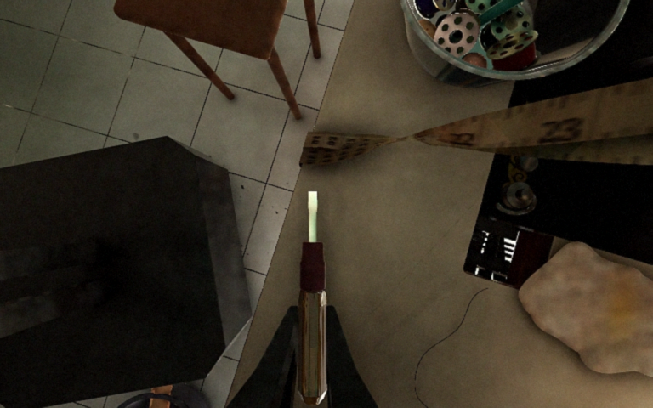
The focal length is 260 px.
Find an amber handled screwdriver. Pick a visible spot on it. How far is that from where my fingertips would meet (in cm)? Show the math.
Where the fingertips would meet: at (312, 314), depth ≈ 10.9 cm
Amber handled screwdriver: at (310, 313), depth ≈ 10.5 cm
Ahead = object depth - fingertip depth = 10.5 - 10.9 = -0.4 cm
Right of the fingertips ≈ 0.0 cm
Down from the fingertips ≈ -0.2 cm
Straight-line distance = √(ahead² + right² + down²) = √((-0.4)² + 0.0² + (-0.2)²) = 0.4 cm
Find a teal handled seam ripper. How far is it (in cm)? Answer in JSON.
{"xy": [493, 11], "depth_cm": 13.1}
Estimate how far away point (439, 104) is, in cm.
14.8
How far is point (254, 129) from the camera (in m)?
0.912
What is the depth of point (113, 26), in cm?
94.5
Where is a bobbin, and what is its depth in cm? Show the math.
Pixel: (445, 38)
Edges: (443, 19), (476, 43)
Size in the image = √((476 - 443)² + (43 - 19)²) = 41 px
True size ≈ 2.0 cm
Distance from the camera = focal length · true size / size in the image = 260 · 2.0 / 41 = 12.7 cm
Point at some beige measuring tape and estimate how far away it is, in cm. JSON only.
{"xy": [593, 115], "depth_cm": 6.2}
